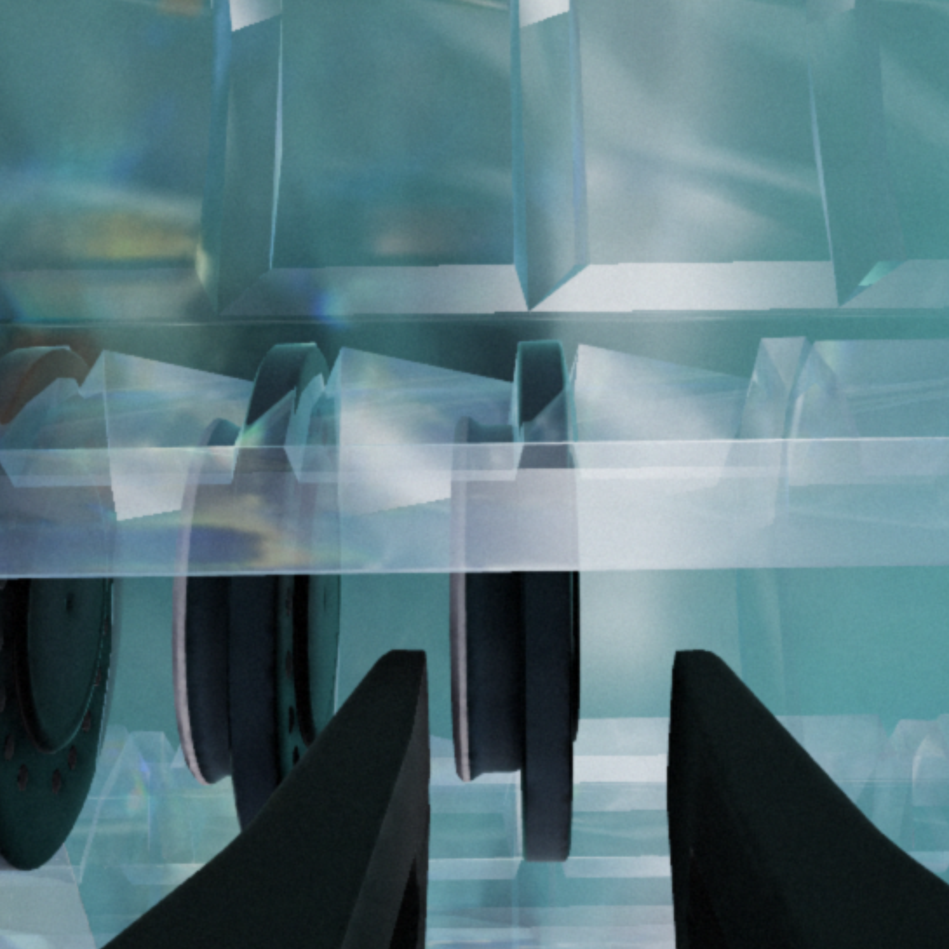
How far must the end effector travel sideways and vertically to aim directly at the spot at (67, 610)?
Answer: left 38 millimetres, then up 3 millimetres
Along the approach axis only, how far from the fingertips to the spot at (67, 610)?
Answer: ~9 millimetres
